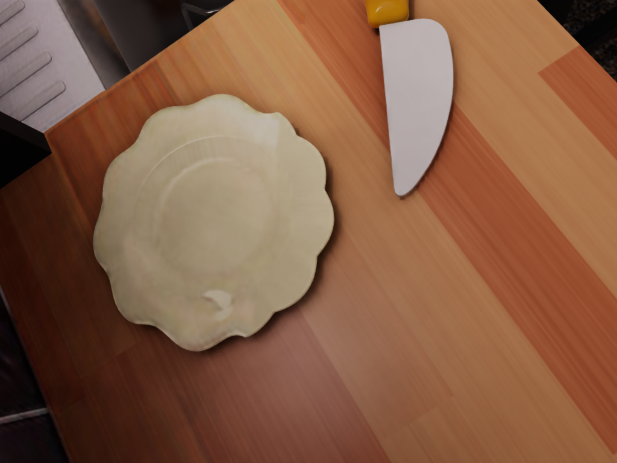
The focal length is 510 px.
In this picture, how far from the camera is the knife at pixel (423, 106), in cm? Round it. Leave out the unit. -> 19
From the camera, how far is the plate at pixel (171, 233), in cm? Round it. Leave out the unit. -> 20
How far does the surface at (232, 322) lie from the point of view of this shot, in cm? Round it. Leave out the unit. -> 18
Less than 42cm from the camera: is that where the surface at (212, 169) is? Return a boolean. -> True
